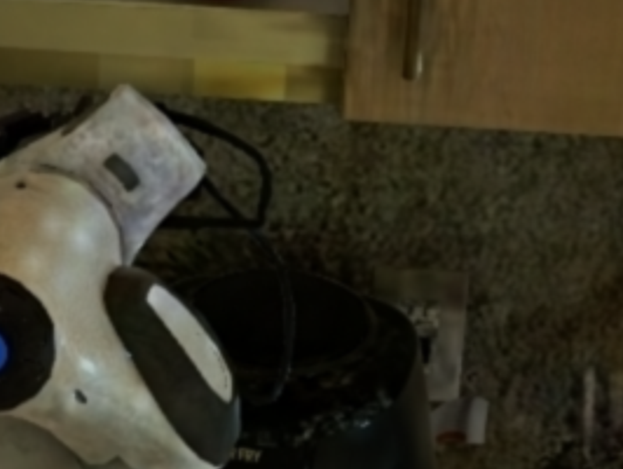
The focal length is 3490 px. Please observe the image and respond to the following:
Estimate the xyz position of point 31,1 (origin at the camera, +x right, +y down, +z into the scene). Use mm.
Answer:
(-186, -155, 2311)

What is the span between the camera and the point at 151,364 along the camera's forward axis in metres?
1.71

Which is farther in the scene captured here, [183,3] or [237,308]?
[237,308]

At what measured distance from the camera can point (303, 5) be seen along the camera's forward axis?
7.607 feet

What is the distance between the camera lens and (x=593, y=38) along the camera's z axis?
229.4cm

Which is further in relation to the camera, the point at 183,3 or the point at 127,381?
the point at 183,3

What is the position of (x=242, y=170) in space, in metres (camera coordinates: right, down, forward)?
(-0.053, -0.050, 2.692)

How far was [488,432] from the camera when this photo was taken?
2808mm

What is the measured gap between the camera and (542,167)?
2683 millimetres

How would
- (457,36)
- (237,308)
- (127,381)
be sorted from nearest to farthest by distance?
1. (127,381)
2. (457,36)
3. (237,308)

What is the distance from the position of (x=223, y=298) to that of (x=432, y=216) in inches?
7.83

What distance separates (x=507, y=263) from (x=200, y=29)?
494 mm

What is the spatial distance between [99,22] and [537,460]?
0.68 m

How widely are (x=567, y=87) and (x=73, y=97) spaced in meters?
0.50

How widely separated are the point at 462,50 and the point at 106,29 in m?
0.24

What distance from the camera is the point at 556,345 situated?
9.071ft

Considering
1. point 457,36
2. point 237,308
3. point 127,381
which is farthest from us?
point 237,308

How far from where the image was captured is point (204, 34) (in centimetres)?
232.0

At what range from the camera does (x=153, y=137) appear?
1.79 m

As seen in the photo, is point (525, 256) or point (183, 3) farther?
point (525, 256)

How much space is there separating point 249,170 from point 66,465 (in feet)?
3.23

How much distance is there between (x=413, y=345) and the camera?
2.60 metres

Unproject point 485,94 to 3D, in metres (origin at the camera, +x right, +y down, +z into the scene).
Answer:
(0.116, -0.092, 2.317)
